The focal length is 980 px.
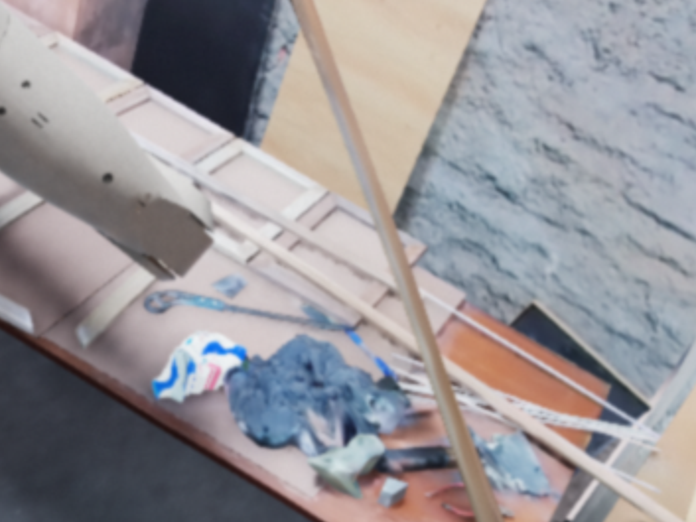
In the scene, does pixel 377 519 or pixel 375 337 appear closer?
pixel 377 519

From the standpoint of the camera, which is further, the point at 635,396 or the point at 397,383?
the point at 635,396

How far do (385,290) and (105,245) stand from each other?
18.07 inches

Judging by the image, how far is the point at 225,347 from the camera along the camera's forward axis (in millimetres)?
1471

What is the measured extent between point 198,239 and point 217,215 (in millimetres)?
632

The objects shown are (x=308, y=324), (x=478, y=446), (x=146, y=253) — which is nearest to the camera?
(x=146, y=253)

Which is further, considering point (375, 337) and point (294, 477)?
point (375, 337)

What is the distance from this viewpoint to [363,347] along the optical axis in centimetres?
160.8

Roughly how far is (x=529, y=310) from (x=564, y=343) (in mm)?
107

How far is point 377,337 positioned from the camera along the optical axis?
5.402 feet

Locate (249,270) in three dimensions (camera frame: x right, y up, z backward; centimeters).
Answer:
(-16.1, -1.8, -168.4)

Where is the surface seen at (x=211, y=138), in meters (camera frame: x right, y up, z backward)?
(-0.250, 0.228, -1.922)

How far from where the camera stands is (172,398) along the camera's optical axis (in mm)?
1426

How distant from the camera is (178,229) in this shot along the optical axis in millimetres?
1069

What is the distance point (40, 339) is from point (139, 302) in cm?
16.0

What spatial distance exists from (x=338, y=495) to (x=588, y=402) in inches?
21.58

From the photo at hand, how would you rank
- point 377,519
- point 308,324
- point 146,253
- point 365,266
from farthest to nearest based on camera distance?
1. point 365,266
2. point 308,324
3. point 377,519
4. point 146,253

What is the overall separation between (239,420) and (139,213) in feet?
1.57

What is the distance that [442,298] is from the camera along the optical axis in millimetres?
1779

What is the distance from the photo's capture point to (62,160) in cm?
93.8

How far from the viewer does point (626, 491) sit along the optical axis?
150.6cm

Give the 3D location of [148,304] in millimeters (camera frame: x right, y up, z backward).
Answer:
(-296, -68, -1546)

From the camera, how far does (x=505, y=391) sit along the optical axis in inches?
65.13
